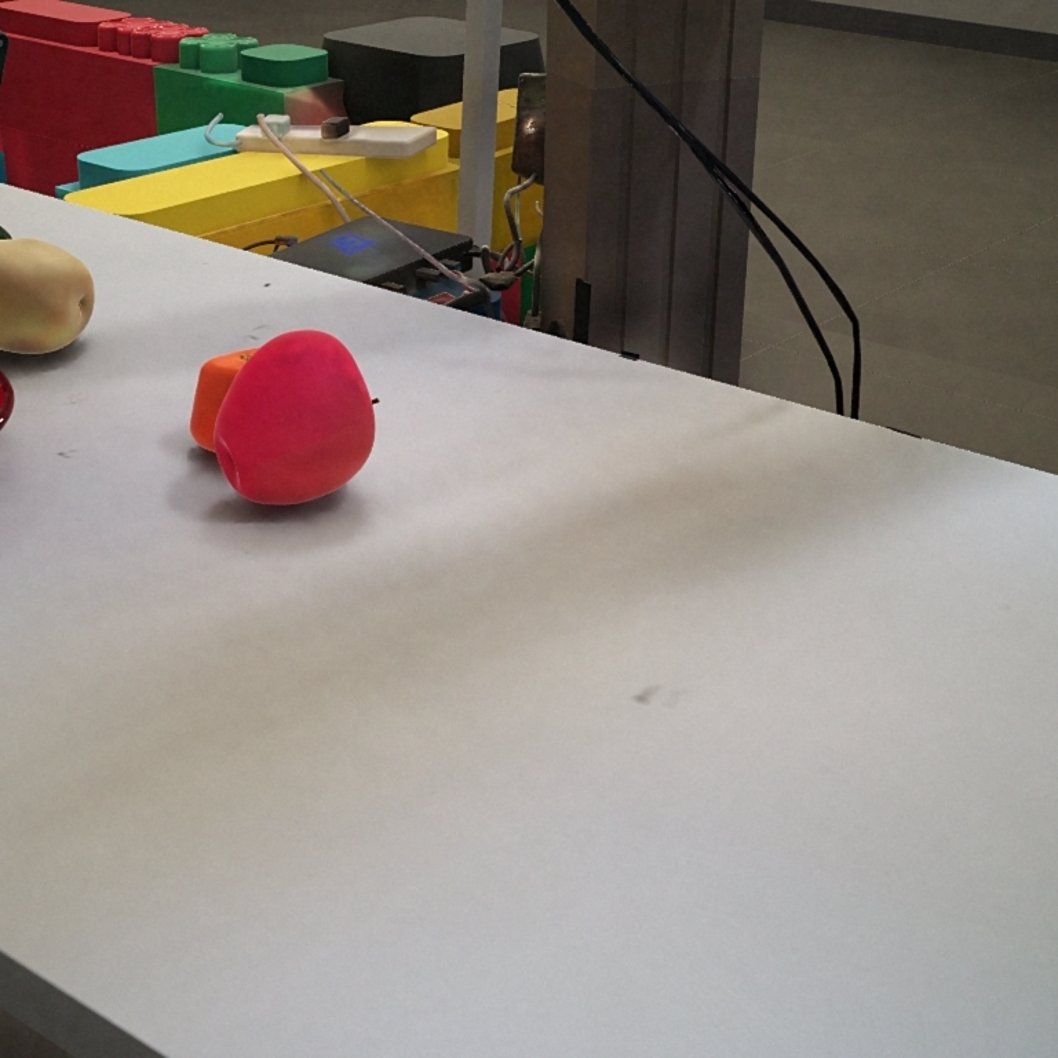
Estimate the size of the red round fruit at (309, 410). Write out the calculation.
True size ≈ 8.4 cm
Edges: (220, 466), (363, 377)
Size in pixels = sqrt((363 - 220)^2 + (466 - 377)^2) = 168 px
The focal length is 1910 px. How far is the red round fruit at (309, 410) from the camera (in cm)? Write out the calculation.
Distance from the camera = focal length * true size / size in pixels = 1910 * 8.4 / 168 = 95.5 cm
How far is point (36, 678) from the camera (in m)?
0.775
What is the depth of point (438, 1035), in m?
0.580
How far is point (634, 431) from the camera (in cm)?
103.5
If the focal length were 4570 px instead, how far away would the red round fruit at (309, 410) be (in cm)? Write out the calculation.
Distance from the camera = focal length * true size / size in pixels = 4570 * 8.4 / 168 = 228.5 cm
